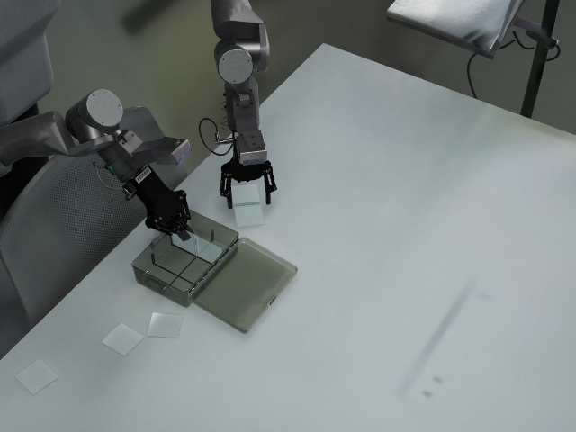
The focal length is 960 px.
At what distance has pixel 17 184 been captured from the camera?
1.890 m

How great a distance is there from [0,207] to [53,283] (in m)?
0.374

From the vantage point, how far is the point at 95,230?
1.731 m

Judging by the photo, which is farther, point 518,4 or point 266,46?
point 518,4

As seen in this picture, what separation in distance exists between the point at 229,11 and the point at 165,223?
0.375m

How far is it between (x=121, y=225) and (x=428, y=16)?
0.801 metres

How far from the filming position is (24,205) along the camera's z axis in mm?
1581

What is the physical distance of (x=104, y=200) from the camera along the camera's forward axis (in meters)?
1.738

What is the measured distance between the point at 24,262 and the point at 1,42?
0.373 meters

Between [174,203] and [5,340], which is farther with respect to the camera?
[5,340]

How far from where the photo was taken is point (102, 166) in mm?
1722

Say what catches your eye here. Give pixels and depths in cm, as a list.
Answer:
- short clear divider (157,326): 158.0 cm
- grey clear plastic box (223,288): 160.4 cm
- long clear divider (249,214): 176.1 cm

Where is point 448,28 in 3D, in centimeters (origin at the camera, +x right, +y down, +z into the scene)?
(33.8, -39.5, 201.6)

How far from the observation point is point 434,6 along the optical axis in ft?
6.802

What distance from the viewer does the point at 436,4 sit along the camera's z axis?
2.080 metres

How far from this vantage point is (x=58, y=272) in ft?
5.449

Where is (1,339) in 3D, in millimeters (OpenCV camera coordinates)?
(-647, 280, 2164)

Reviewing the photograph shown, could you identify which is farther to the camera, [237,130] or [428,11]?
[428,11]
